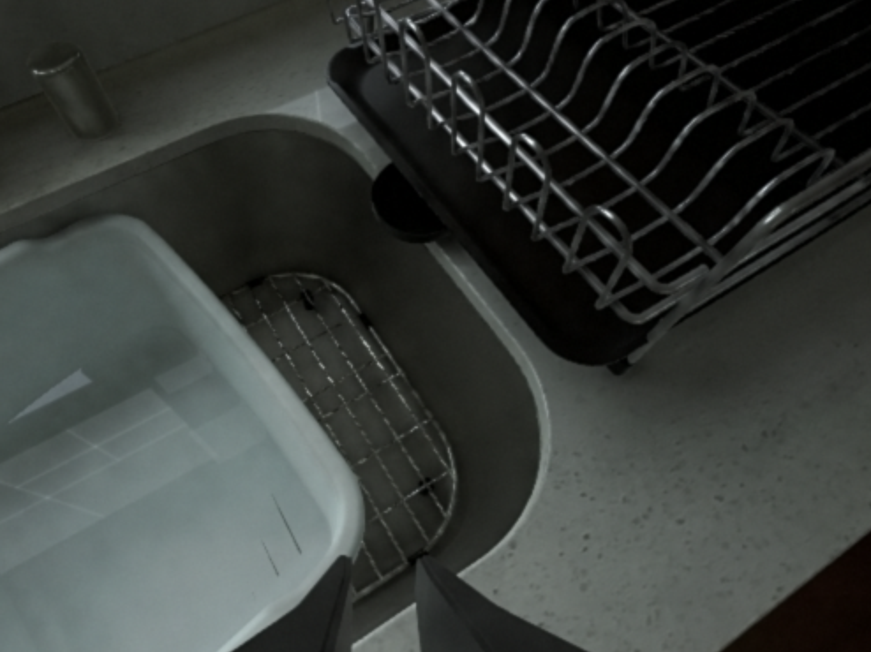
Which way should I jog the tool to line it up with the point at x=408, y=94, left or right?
Right.
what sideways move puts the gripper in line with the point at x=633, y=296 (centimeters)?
Right by 16.5 centimeters.
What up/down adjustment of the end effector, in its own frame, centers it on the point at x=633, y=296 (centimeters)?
Down by 5.0 centimeters.
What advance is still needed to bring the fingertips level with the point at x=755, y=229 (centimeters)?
About 13.9 centimeters.
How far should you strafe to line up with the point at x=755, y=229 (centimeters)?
Right by 15.7 centimeters.
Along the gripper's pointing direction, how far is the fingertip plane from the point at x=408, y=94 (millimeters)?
About 292 millimeters.
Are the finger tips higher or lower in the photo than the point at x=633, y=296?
Lower.
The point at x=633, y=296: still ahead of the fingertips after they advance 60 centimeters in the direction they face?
No.
